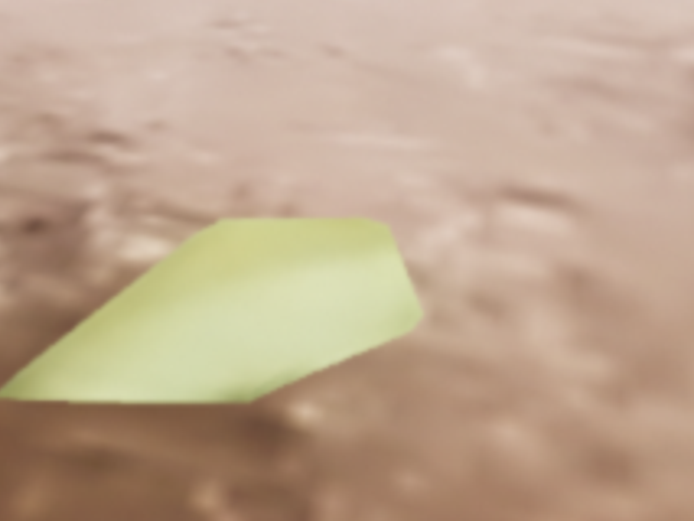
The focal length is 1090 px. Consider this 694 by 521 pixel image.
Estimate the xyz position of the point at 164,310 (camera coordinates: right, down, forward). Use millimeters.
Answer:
(-32, 9, 190)

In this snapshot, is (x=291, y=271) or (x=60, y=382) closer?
(x=60, y=382)

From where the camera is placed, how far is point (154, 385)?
17.6cm

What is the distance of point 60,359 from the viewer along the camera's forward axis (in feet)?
0.582

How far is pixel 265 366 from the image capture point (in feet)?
0.603

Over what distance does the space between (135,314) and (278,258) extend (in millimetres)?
31

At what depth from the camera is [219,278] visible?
0.199 m

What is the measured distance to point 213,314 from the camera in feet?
0.625

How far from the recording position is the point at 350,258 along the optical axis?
209 mm

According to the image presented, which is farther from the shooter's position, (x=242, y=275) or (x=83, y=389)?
(x=242, y=275)

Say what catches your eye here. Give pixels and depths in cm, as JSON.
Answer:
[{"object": "flat green scrap", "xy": [177, 340], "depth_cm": 18.4}]

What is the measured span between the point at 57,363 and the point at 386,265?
66 mm

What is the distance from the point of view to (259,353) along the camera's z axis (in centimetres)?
18.5

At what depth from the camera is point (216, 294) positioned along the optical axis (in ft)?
0.639

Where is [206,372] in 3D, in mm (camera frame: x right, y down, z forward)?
(-24, 19, 180)

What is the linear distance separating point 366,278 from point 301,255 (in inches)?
0.51
